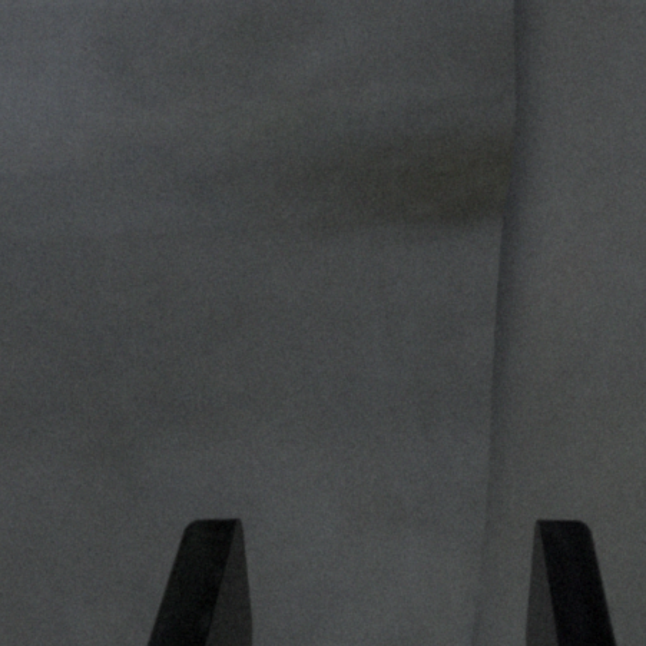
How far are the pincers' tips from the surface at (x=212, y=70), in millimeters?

~114 mm

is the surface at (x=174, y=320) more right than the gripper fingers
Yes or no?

no

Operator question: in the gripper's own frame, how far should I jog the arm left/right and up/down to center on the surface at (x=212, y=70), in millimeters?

35 mm left, 39 mm up

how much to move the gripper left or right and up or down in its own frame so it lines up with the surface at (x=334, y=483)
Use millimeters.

15 mm left, 61 mm down

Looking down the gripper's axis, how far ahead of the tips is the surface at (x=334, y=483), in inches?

~4.2 in

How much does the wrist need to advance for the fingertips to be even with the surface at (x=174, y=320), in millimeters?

~104 mm

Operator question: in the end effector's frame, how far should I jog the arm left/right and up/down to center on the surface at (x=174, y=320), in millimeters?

48 mm left, 16 mm down

